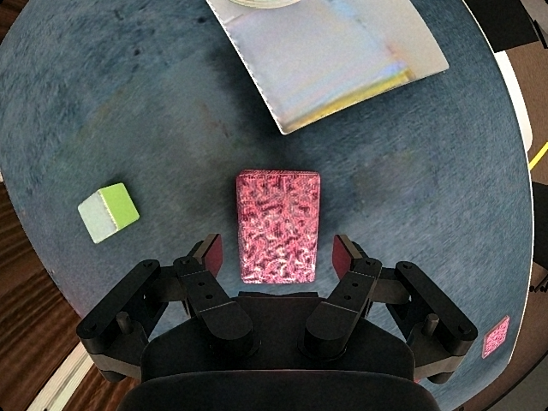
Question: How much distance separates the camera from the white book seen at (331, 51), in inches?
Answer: Estimated at 5 inches.

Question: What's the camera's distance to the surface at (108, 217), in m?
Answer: It's about 0.15 meters away.

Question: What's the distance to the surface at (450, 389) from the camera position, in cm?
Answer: 27 centimeters.

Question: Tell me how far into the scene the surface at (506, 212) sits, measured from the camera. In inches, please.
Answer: About 7 inches from the camera.

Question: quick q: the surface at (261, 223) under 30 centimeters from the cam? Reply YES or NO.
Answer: YES

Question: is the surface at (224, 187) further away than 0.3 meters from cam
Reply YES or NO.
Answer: NO

